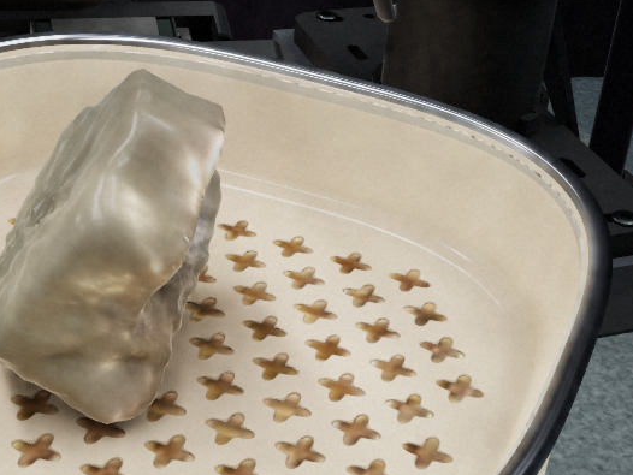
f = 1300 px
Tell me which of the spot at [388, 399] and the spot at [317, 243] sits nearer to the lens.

The spot at [388, 399].

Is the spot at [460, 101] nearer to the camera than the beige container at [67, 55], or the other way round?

The beige container at [67, 55].

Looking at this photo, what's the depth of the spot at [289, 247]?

26.4 centimetres.

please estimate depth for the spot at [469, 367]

23.4 centimetres.

